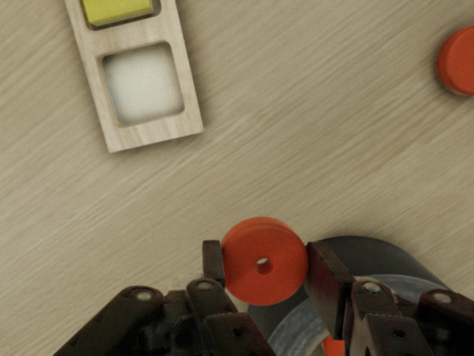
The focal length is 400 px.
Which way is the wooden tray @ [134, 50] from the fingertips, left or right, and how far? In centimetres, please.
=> 6.0 cm left
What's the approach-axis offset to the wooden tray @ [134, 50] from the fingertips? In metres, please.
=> 0.071 m
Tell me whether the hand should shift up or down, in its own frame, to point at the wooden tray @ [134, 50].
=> up
